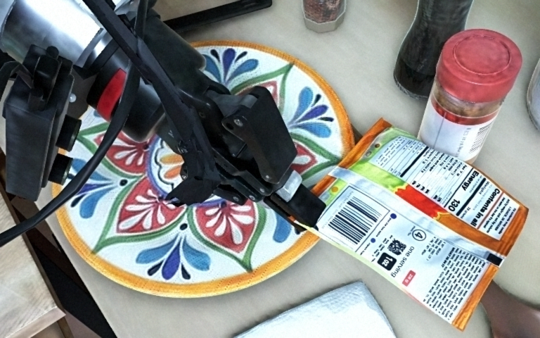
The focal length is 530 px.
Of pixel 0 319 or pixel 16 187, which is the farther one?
pixel 0 319

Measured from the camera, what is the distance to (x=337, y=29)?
1.839 ft

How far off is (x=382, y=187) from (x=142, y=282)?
0.640 feet

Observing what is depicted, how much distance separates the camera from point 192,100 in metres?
0.328

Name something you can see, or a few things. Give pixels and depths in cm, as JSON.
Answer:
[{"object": "food packet", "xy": [444, 229], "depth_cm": 36.6}, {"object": "black spoon", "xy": [235, 11], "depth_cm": 57.7}]

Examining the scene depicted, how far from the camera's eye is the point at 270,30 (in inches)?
22.35

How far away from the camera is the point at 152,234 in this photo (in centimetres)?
44.0

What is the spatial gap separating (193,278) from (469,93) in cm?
24.3

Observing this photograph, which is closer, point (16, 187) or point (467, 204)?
point (16, 187)

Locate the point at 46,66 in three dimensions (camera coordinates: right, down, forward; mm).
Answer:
(-94, -43, 225)

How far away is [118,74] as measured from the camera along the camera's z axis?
1.050ft

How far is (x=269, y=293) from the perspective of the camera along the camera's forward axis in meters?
0.415

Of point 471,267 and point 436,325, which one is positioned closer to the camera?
point 471,267

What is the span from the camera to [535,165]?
45.6cm

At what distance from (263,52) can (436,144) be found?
7.70 inches

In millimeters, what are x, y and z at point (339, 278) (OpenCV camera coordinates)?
(55, 86, 417)

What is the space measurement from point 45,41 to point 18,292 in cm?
28.3

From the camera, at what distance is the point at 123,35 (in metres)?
0.148
